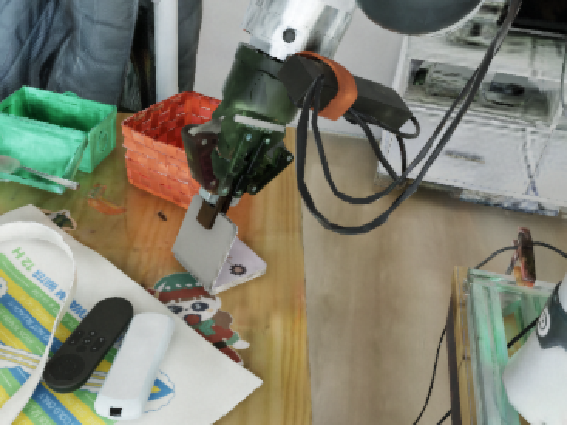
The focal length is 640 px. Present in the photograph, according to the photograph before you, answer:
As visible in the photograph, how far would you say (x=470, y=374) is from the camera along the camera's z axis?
873 millimetres

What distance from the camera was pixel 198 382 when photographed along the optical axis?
1.716 ft

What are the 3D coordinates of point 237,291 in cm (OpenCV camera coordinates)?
(-4.7, 7.9, 63.6)

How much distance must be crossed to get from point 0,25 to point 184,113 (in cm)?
42.8

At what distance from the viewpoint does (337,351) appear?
1.885 meters

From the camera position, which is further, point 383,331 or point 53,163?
point 383,331

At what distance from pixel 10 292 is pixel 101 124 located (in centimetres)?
26.1

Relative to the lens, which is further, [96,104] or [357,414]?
[357,414]

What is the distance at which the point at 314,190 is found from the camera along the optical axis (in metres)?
2.591

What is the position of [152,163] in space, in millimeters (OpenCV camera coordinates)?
(-150, -57, 725)

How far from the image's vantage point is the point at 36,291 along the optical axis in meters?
0.598

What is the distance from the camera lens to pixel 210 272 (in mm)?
616

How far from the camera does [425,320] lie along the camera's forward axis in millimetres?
2042

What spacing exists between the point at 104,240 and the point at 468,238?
6.454ft

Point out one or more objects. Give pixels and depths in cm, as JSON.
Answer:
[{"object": "green box", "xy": [68, 136], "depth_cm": 75.5}, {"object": "small book", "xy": [217, 272], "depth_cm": 61.3}]

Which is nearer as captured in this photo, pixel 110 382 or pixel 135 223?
pixel 110 382

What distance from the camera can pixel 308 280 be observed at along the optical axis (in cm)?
213.2

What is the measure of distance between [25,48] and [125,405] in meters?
0.785
